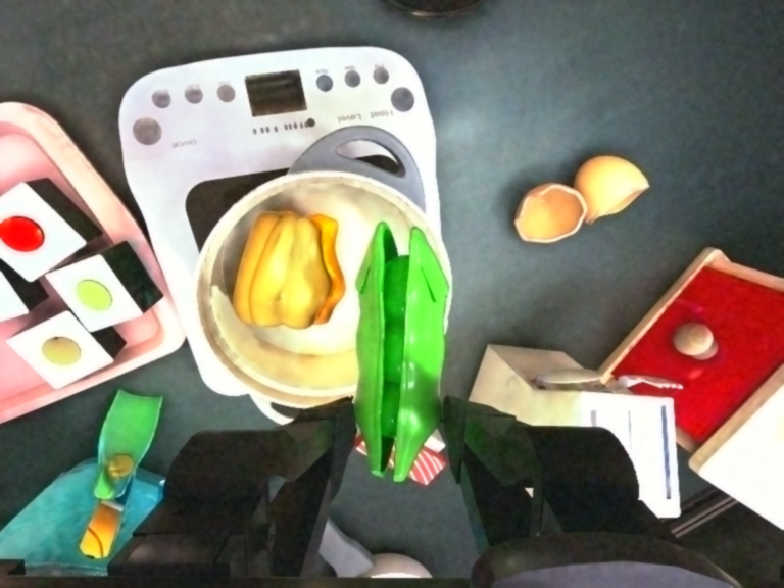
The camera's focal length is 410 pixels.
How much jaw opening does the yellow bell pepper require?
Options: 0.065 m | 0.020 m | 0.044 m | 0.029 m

0.044 m

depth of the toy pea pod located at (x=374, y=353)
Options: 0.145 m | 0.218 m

0.145 m

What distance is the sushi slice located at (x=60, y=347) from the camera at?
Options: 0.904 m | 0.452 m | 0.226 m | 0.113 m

0.226 m

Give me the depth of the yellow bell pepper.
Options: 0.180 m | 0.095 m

0.180 m

